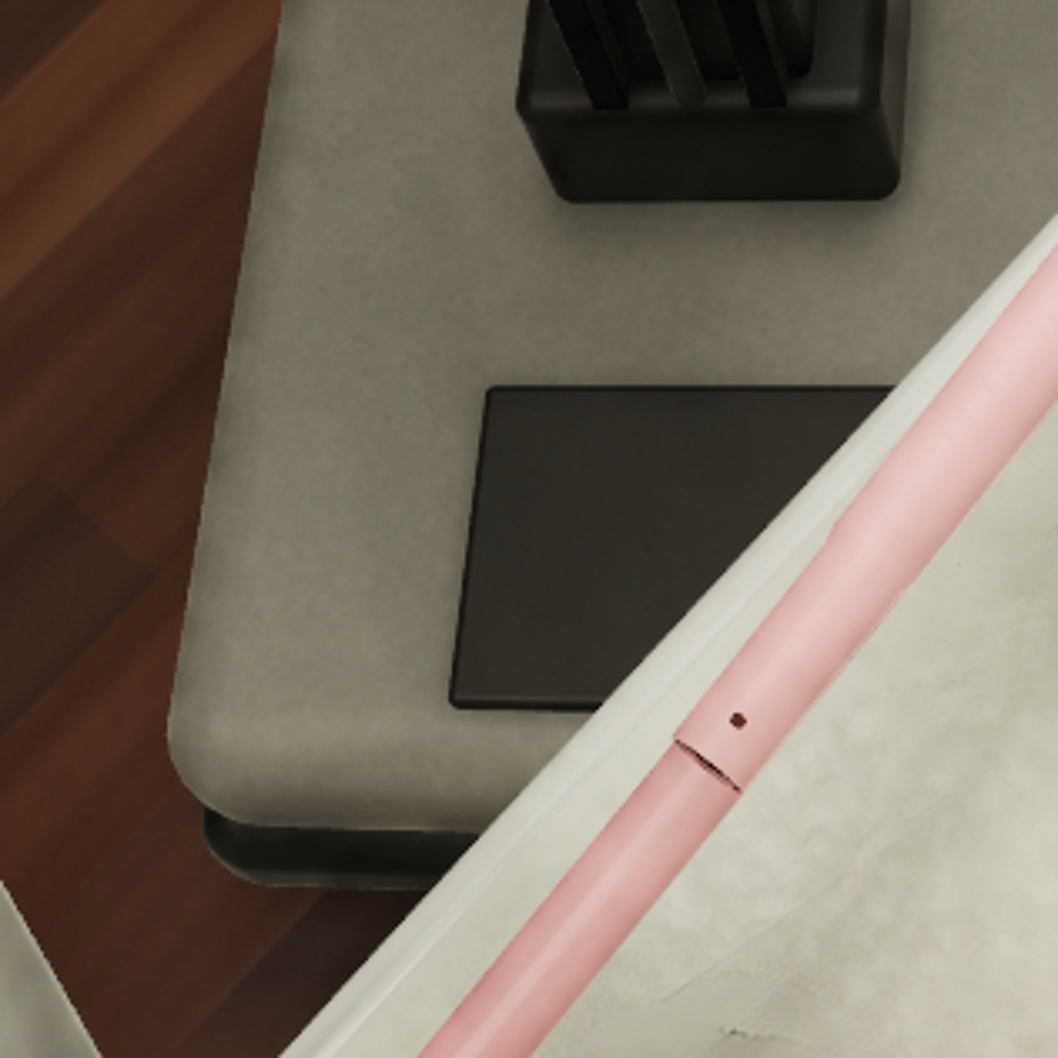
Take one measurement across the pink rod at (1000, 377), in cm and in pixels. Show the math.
True size ~ 1.6 cm
Edges: (971, 354), (1047, 414)
Size in the image = sqrt((1047 - 971)**2 + (414 - 354)**2) = 97 px
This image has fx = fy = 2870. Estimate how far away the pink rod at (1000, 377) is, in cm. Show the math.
Distance from the camera = focal length * true size / size in the image = 2870 * 1.6 / 97 = 47.3 cm
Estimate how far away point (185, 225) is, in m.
1.556
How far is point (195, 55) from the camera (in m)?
1.597
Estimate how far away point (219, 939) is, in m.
1.399
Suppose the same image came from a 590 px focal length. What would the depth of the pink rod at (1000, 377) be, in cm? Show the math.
Distance from the camera = focal length * true size / size in the image = 590 * 1.6 / 97 = 9.7 cm
